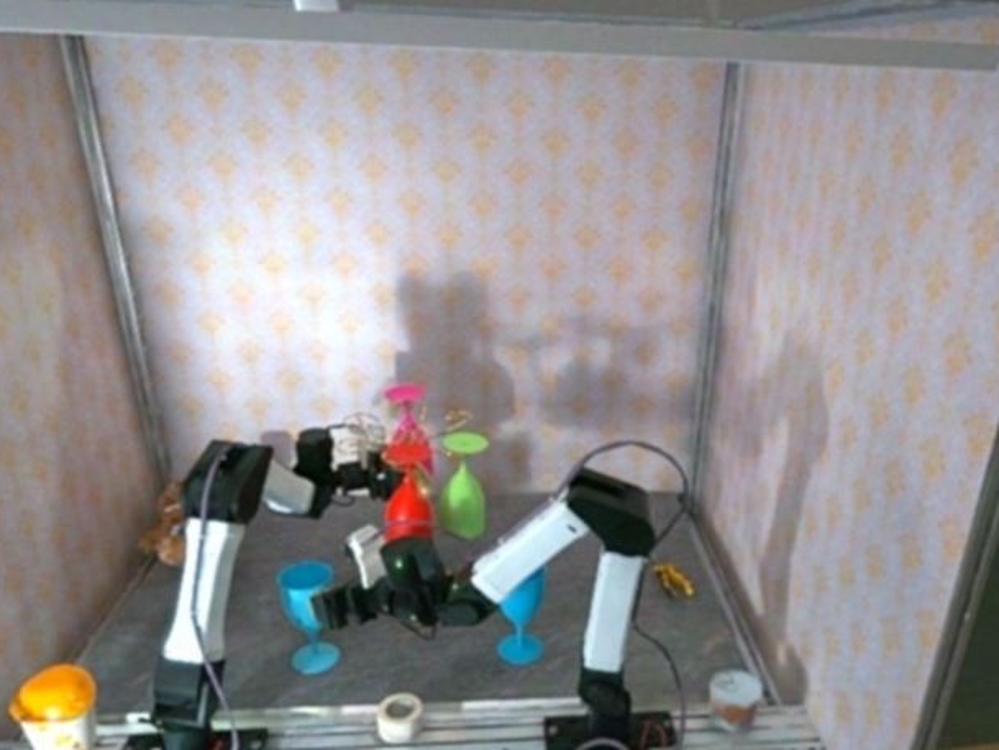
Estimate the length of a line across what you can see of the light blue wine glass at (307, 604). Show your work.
True size ~ 18.4 cm
Edges: (302, 563), (316, 672)
Apparent size = sqrt((316 - 302)**2 + (672 - 563)**2) = 110 px
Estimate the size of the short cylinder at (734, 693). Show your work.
True size ~ 9.5 cm
Edges: (725, 731), (740, 671)
Apparent size = sqrt((740 - 725)**2 + (731 - 671)**2) = 62 px
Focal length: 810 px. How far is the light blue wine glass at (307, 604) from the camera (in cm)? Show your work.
Depth = focal length * true size / apparent size = 810 * 18.4 / 110 = 135.5 cm
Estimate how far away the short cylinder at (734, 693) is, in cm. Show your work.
Depth = focal length * true size / apparent size = 810 * 9.5 / 62 = 124.1 cm
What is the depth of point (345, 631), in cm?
143.5
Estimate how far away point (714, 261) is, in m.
1.70
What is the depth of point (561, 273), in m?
1.72
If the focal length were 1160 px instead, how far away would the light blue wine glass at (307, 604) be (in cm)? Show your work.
Depth = focal length * true size / apparent size = 1160 * 18.4 / 110 = 194.0 cm
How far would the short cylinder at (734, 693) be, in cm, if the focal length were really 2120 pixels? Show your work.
Depth = focal length * true size / apparent size = 2120 * 9.5 / 62 = 324.8 cm
